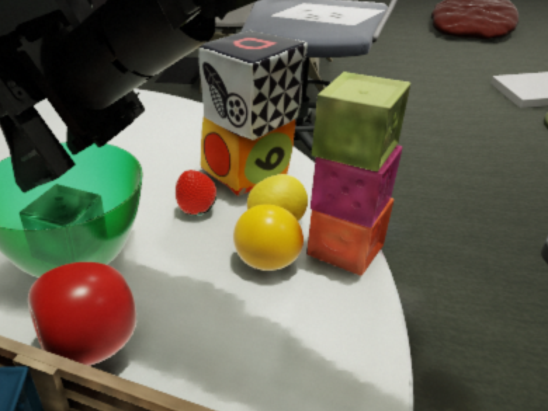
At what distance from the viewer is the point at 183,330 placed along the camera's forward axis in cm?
38.7

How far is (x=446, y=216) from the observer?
6.078 ft

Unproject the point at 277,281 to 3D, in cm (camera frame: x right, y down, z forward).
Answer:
(0.0, 6.7, 44.3)

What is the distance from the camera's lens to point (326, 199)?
1.425 feet

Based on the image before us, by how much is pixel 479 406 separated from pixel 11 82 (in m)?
1.236

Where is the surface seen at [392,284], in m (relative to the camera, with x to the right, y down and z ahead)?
(0.098, 0.068, 0.451)

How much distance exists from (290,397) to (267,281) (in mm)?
117

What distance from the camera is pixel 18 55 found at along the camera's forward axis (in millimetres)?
309

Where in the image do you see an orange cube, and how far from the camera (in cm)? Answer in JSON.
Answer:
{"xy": [353, 246], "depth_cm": 44.7}

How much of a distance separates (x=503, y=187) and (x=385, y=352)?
1.819 meters

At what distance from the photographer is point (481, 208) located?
1.907 meters

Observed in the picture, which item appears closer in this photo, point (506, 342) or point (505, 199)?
point (506, 342)

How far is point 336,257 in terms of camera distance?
0.463m

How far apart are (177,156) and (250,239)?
0.246 meters

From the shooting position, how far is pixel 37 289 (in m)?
0.314

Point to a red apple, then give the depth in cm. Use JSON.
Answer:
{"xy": [94, 320], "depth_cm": 31.1}

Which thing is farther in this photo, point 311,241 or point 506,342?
point 506,342

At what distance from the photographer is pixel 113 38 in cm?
29.4
